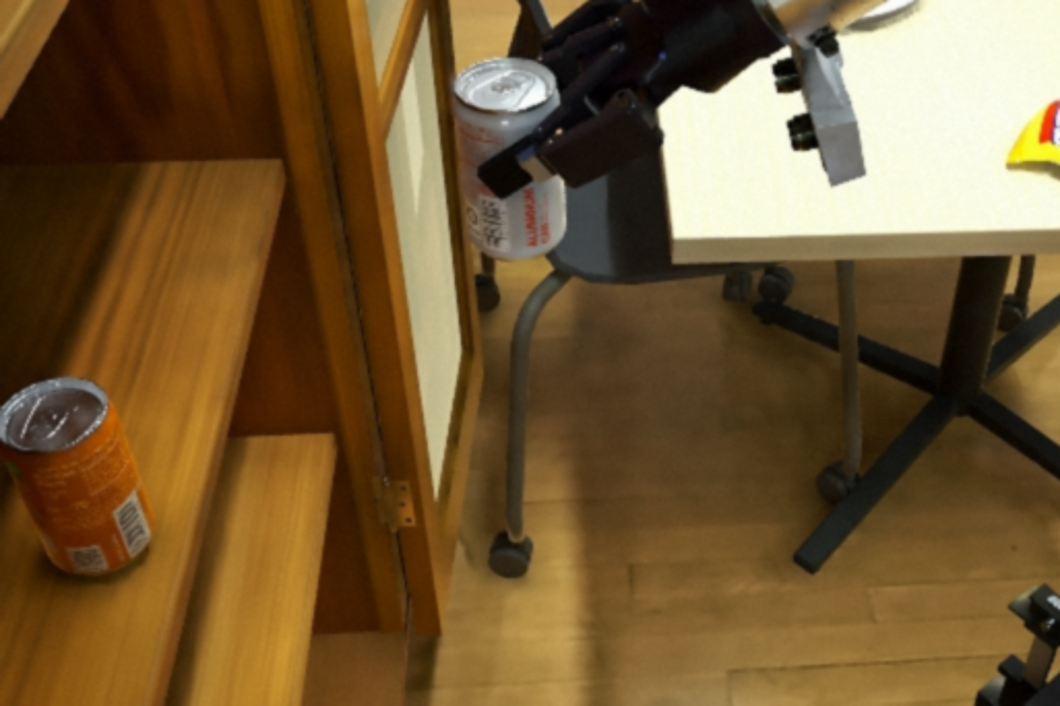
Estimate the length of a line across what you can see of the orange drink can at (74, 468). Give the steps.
Real size: about 11.1 cm
Edges: (36, 384), (120, 567)
Size in pixels = sqrt((120 - 36)^2 + (567 - 384)^2) = 201 px
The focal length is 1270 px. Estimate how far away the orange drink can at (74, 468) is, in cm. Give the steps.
Distance from the camera = focal length * real size / size in pixels = 1270 * 11.1 / 201 = 70.1 cm
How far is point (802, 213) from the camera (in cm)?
108.7
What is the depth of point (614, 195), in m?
1.626
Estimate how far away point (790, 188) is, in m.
1.115
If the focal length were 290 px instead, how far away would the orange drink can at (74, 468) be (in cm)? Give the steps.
Distance from the camera = focal length * real size / size in pixels = 290 * 11.1 / 201 = 16.0 cm
